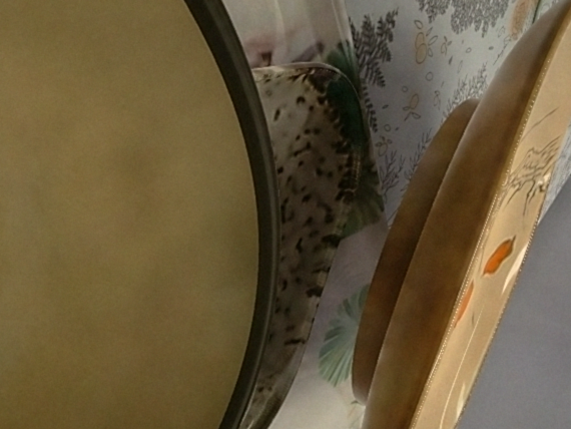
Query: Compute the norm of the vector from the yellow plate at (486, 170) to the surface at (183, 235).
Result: 2.4 inches
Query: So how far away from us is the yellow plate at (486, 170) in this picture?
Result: 3.8 inches
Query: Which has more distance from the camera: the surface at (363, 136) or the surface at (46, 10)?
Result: The surface at (363, 136)
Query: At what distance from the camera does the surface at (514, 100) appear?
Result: 3.8 inches
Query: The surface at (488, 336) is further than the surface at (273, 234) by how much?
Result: 6.8 inches
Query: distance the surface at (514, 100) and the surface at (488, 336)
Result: 7.6 inches
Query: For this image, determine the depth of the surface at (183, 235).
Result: 3.5 inches
